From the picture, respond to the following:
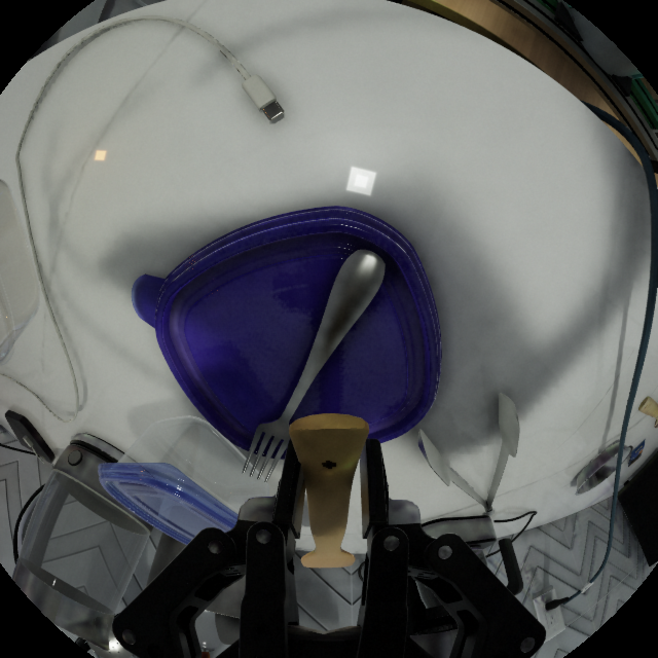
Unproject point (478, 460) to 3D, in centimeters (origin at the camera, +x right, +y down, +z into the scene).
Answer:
(15.0, 13.1, 23.0)

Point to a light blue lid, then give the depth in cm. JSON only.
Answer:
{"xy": [174, 510], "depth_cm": 15.5}

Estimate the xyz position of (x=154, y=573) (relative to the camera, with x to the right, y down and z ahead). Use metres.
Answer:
(-0.220, 0.308, 0.203)

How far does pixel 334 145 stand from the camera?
0.109 m

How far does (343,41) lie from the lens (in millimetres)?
81

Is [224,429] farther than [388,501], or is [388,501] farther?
[224,429]

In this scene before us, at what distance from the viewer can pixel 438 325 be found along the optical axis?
0.149 meters

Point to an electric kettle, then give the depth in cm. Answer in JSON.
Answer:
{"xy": [75, 505], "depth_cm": 15.8}

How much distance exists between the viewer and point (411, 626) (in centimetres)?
20.2

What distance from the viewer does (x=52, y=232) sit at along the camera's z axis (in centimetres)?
12.1

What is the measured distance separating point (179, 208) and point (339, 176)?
0.084 meters

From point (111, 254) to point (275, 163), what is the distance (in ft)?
0.384

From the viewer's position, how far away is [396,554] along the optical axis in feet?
0.199

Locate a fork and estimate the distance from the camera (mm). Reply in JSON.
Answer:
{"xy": [345, 293], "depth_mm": 133}

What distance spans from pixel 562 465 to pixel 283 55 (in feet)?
1.676

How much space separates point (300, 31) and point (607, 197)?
210 mm

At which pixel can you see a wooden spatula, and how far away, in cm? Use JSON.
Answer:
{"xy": [330, 470], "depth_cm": 9.5}

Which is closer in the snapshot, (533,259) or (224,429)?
(533,259)

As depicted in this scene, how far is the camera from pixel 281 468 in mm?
231

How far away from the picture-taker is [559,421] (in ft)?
0.682
